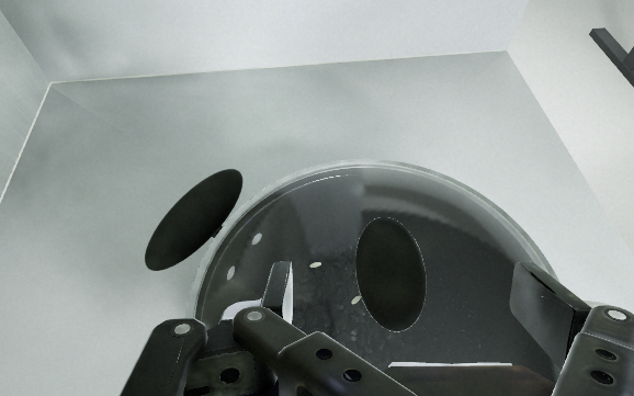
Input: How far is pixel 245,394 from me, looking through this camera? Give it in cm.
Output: approximately 10.8 centimeters
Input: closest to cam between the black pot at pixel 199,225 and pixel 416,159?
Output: the black pot at pixel 199,225
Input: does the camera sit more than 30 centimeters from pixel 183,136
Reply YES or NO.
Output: YES
